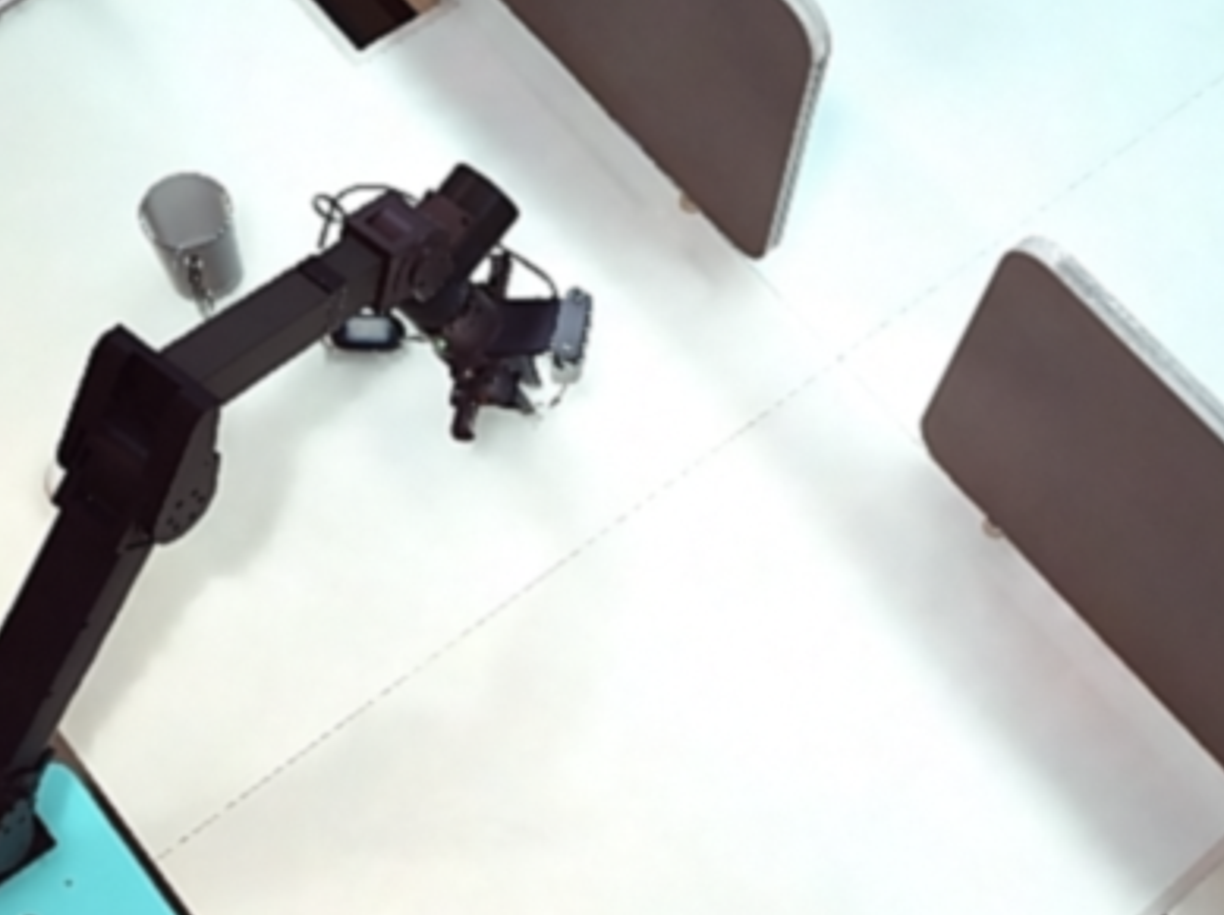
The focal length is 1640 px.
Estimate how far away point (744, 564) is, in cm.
135.5
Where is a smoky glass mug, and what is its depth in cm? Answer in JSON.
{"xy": [177, 237], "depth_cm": 141.3}
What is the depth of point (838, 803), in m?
1.285
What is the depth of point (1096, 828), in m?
1.290
